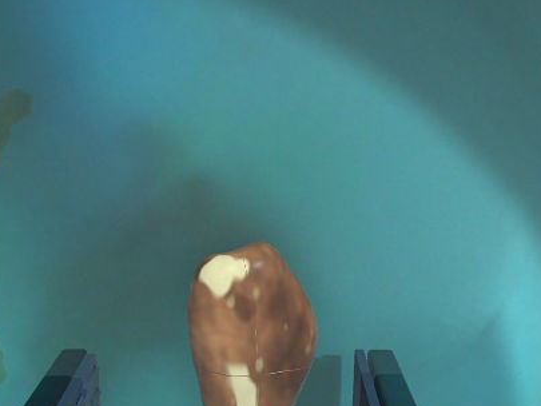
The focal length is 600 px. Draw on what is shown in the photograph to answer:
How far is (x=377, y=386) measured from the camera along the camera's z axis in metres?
0.127

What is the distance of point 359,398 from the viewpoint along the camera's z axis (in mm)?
131

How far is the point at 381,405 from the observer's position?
12.2cm

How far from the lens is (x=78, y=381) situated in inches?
5.03

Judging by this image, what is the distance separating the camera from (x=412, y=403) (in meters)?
0.119

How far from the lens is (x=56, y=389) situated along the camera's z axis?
0.124m

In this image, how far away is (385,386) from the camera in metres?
0.125

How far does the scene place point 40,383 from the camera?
4.95 inches
